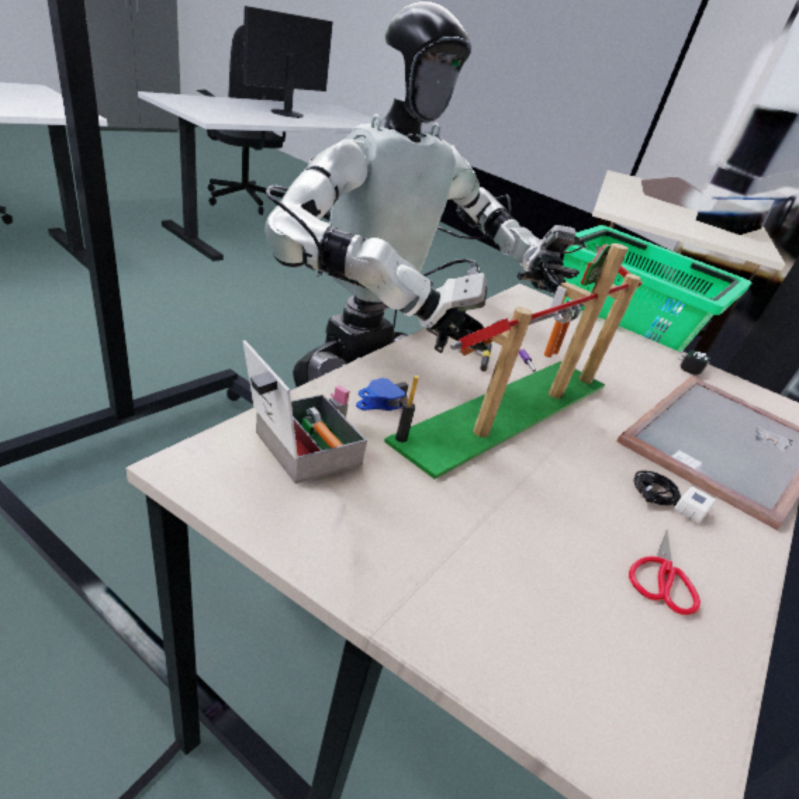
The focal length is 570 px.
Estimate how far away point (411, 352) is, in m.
1.125
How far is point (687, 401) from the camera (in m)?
1.126
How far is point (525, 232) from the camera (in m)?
1.213
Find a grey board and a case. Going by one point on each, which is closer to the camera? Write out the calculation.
Grey board: at (720, 432), depth ≈ 105.0 cm
Case: at (300, 457), depth ≈ 73.9 cm
Comparison: 73.9 < 105.0
Closer: case
